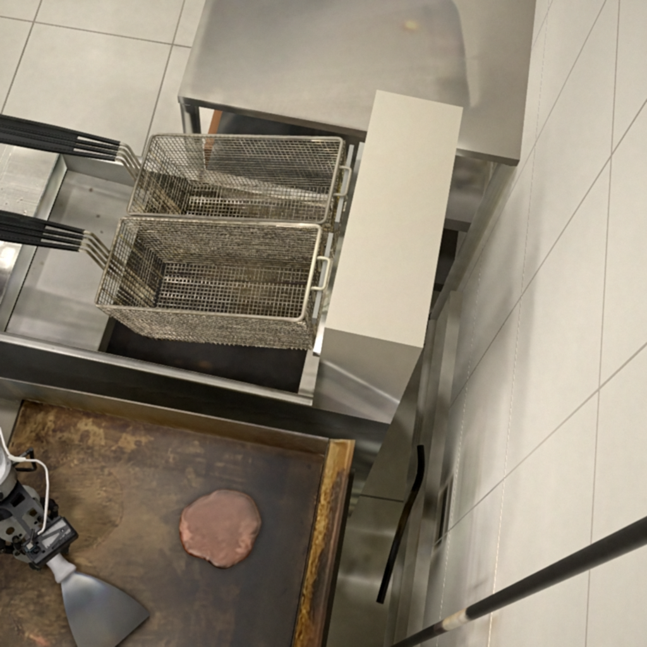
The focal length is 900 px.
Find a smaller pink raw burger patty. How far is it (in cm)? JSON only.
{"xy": [218, 539], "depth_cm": 139.7}
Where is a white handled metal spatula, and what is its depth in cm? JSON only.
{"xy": [103, 612], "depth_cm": 133.5}
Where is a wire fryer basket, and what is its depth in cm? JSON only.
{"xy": [29, 234], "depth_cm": 134.8}
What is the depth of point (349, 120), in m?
1.765
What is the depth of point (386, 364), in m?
1.267
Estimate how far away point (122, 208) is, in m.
1.700
